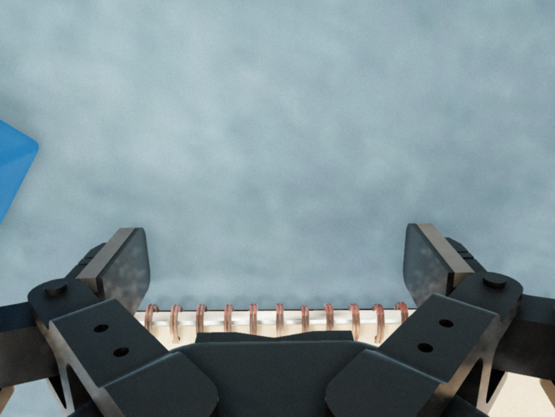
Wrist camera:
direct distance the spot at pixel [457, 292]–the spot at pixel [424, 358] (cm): 3.3
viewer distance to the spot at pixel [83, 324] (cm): 8.2
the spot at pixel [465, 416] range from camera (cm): 6.8
